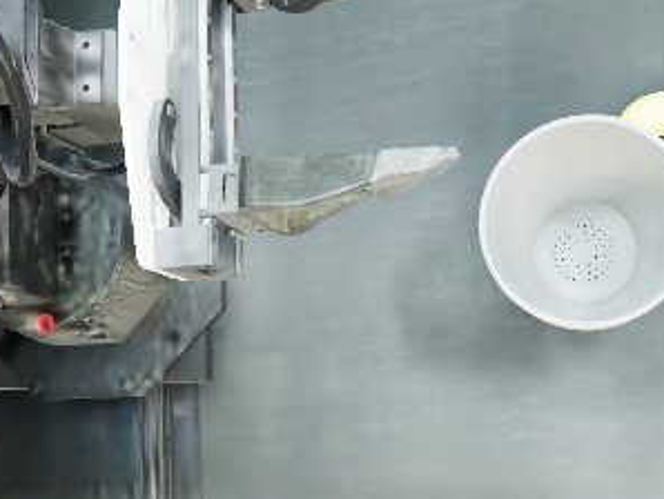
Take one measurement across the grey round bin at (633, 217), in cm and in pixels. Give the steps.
Physical size: about 12.4 cm
Edges: (589, 115), (589, 329)
Apparent size = 329 - 115 = 214 px
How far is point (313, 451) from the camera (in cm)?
67.7
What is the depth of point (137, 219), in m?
0.35
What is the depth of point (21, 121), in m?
0.27
